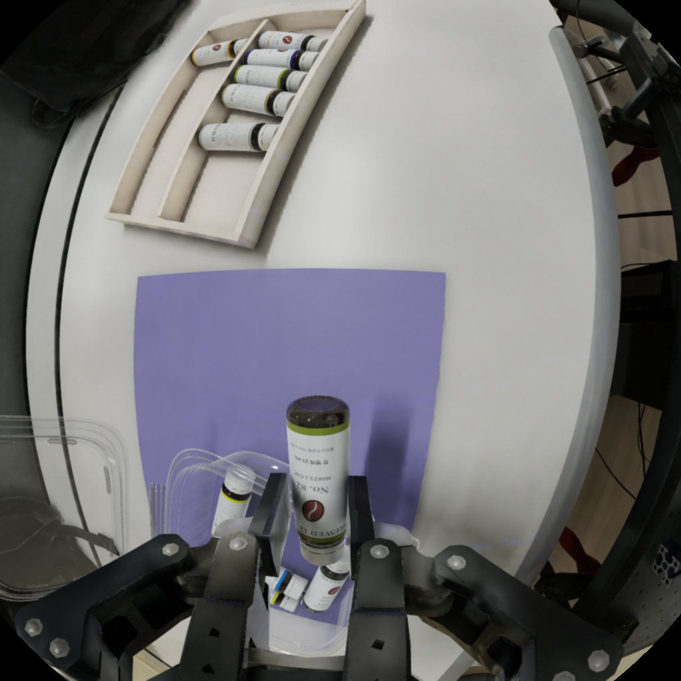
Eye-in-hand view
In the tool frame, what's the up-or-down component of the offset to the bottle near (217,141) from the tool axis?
20.4 centimetres up.

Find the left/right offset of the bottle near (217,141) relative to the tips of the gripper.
8.8 centimetres to the left.

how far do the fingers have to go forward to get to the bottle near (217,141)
Approximately 10.8 centimetres.

